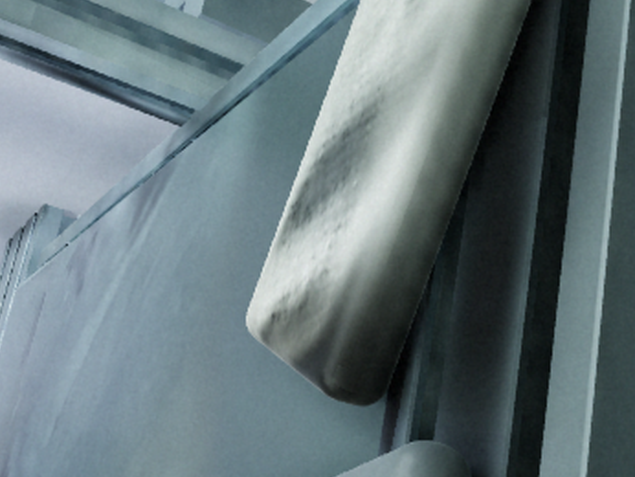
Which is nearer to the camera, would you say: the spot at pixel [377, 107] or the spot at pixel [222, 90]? spot at pixel [377, 107]
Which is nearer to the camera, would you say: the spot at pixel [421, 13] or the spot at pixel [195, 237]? spot at pixel [421, 13]
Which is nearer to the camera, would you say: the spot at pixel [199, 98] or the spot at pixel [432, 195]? spot at pixel [432, 195]
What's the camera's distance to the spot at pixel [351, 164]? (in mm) 217
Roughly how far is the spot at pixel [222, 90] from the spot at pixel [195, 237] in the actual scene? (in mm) 68
